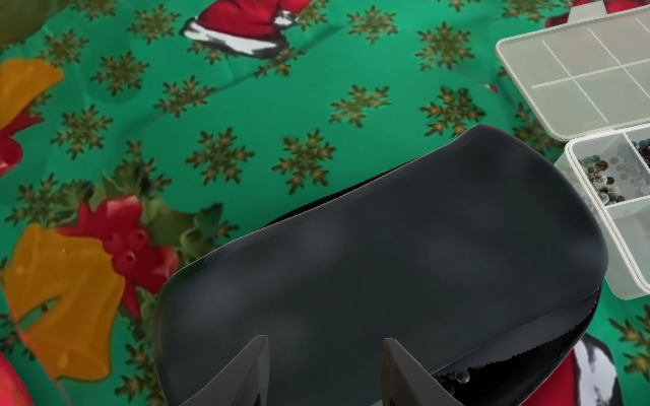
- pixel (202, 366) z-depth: 16.8 centimeters
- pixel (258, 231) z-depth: 19.5 centimeters
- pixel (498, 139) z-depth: 20.3 centimeters
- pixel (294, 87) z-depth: 29.6 centimeters
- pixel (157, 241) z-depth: 25.1 centimeters
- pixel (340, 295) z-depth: 17.6 centimeters
